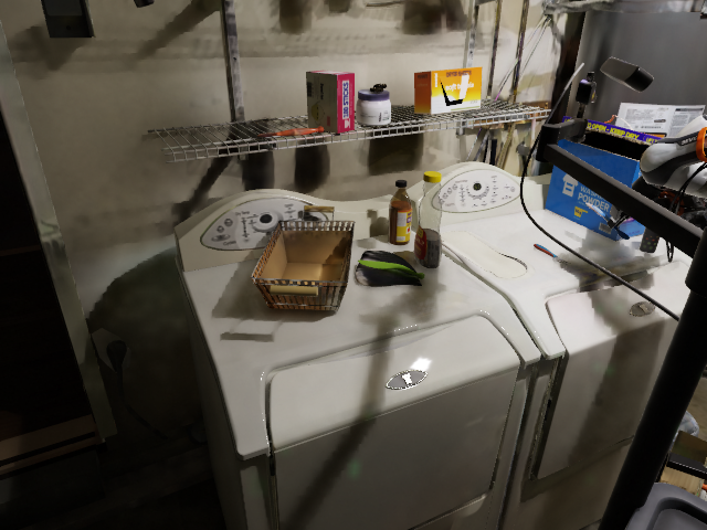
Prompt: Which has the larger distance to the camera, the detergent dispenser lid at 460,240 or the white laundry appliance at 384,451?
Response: The detergent dispenser lid

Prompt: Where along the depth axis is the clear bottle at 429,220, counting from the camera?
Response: 1.22 m

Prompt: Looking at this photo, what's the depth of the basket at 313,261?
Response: 1.28 m

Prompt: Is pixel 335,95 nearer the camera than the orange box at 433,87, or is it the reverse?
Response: Pixel 335,95

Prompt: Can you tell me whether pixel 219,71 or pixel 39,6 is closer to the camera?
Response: Pixel 39,6

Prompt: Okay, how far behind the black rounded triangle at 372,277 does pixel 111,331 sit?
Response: 0.35 m

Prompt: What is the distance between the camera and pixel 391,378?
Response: 0.96 m

